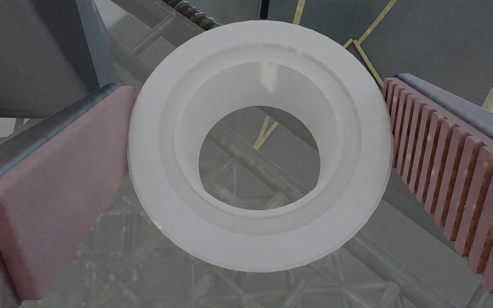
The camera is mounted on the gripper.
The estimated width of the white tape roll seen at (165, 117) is 66 millimetres.
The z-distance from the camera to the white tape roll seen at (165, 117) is 95 millimetres.
